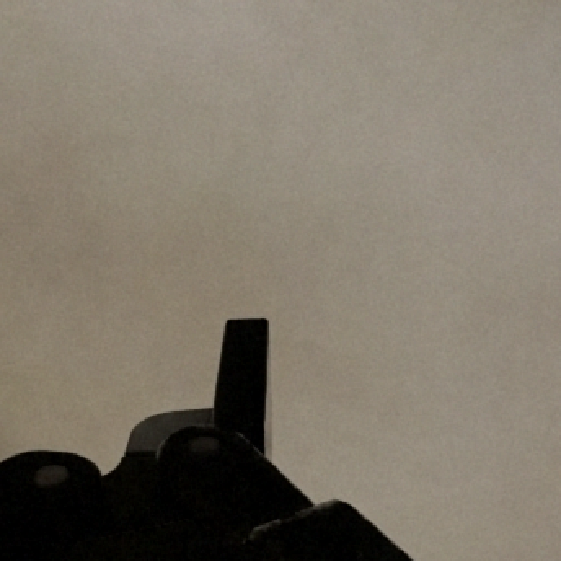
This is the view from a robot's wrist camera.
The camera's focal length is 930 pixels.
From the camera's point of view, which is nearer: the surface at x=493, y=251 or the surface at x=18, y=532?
the surface at x=18, y=532
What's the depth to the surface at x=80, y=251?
around 53.3 cm
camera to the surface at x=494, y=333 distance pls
around 59.9 cm
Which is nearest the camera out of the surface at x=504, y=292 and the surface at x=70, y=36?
the surface at x=70, y=36
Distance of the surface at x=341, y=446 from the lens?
around 60.2 cm
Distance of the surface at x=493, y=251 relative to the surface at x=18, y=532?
around 51.1 cm
